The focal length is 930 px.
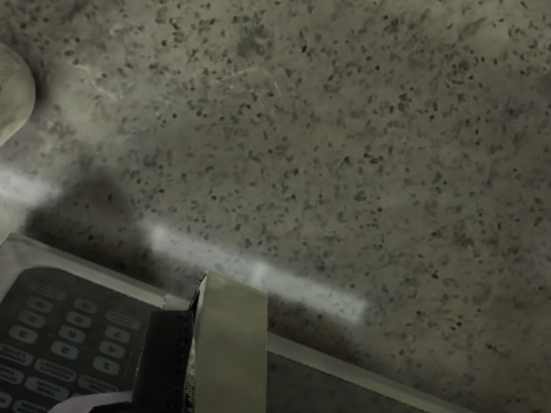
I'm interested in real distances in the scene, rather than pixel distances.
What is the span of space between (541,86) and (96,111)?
0.754 feet

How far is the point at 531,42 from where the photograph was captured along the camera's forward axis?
18.64 inches

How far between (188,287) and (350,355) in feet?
0.329

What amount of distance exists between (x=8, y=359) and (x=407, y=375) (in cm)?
24.7

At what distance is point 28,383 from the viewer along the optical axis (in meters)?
0.365

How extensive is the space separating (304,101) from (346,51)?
33 millimetres

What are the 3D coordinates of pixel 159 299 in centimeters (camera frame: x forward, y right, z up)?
(48.2, -6.0, -4.8)

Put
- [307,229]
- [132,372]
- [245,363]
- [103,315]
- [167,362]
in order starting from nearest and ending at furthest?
[167,362] → [245,363] → [132,372] → [103,315] → [307,229]

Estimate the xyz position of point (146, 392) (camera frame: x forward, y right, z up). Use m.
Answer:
(0.129, -0.018, -0.026)

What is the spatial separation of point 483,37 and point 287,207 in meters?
0.134

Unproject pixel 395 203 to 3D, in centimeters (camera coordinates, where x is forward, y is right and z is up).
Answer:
(50.2, 6.4, 0.2)

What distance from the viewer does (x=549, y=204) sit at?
0.502 meters

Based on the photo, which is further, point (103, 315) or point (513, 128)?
point (513, 128)

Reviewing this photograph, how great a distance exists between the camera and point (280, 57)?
476 mm

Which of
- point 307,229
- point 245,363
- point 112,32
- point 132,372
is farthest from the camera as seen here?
point 307,229

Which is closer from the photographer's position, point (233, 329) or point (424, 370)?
point (233, 329)

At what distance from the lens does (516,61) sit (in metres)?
0.477

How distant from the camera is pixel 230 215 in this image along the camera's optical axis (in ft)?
1.656

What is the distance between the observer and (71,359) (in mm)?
393

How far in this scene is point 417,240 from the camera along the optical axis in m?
0.509

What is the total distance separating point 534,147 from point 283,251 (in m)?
0.144

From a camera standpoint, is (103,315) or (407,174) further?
(407,174)

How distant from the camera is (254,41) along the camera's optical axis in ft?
1.555
